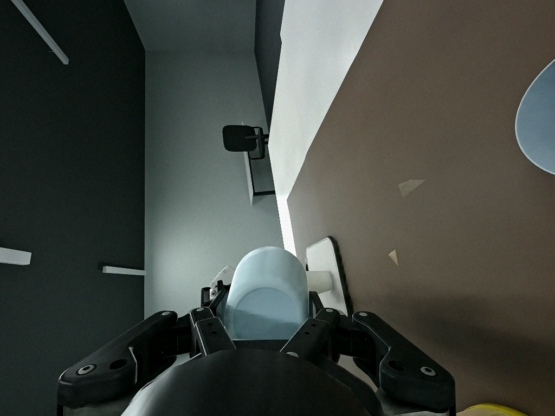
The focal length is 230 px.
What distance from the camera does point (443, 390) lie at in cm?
7.7

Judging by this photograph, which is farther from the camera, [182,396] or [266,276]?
[266,276]

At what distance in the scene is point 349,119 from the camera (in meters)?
0.516

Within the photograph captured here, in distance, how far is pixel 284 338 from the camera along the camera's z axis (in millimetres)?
153

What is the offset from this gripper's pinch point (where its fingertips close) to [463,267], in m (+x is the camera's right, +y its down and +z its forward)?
(0.241, -0.001, 0.105)

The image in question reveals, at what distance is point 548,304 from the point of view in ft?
0.695

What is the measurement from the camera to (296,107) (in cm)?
87.5

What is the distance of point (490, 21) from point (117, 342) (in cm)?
39.9

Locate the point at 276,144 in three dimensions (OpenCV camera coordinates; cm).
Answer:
(-0.5, -39.3, 141.8)

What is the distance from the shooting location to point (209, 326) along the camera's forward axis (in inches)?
4.22

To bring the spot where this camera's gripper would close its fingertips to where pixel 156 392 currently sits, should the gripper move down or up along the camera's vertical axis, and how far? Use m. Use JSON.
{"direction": "up", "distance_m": 0.037}

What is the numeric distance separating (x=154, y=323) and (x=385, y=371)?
0.108 m

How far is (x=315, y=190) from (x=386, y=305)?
414mm

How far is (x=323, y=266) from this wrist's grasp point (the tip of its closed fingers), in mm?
593

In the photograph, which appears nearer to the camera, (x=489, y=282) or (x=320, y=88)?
(x=489, y=282)

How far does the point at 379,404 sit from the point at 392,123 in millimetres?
406

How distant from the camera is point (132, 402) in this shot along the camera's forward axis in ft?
0.172

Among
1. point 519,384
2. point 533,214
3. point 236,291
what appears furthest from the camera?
point 519,384

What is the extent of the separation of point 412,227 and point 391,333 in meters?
0.307

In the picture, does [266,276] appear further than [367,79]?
No

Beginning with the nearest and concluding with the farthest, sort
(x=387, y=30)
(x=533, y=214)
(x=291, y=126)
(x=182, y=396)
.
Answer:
1. (x=182, y=396)
2. (x=533, y=214)
3. (x=387, y=30)
4. (x=291, y=126)

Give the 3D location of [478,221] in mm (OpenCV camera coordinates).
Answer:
(232, 15, 265)

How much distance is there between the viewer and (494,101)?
0.236 meters

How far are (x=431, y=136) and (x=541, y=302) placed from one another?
21.5 centimetres

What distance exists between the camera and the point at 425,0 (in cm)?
29.9

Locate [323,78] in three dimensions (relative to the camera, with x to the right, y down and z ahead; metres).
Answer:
(0.125, -0.348, 0.619)

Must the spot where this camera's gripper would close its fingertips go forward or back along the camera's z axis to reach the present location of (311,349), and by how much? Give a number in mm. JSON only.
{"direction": "back", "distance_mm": 95}
